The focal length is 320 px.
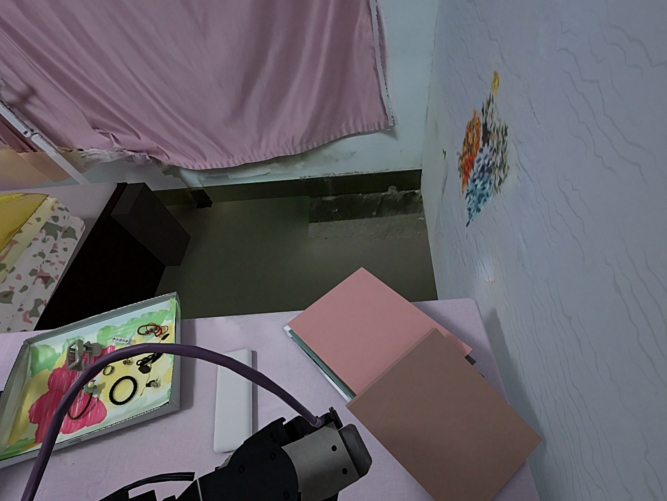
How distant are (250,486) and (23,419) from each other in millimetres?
767

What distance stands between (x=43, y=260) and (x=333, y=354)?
122.3 centimetres

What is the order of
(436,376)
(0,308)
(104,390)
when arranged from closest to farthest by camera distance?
1. (436,376)
2. (104,390)
3. (0,308)

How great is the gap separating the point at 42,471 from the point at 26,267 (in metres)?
1.26

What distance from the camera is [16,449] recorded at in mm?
637

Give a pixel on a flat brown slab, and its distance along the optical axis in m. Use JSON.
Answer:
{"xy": [447, 395], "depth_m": 0.505}

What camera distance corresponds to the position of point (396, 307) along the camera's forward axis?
23.66 inches

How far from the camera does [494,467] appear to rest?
49.9cm

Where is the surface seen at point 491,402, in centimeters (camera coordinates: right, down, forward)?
(25.5, 24.5, 51.6)

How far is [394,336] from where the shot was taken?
0.57 metres

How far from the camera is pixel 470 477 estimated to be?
1.606 ft

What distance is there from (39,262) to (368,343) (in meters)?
1.26

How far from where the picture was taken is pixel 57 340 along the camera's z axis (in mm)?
759

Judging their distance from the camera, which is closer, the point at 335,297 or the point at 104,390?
the point at 335,297

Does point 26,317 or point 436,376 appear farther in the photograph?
point 26,317

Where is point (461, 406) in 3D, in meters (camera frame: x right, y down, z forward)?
(0.203, 0.246, 0.506)

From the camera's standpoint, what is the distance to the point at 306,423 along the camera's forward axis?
356mm

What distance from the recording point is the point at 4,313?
40.52 inches
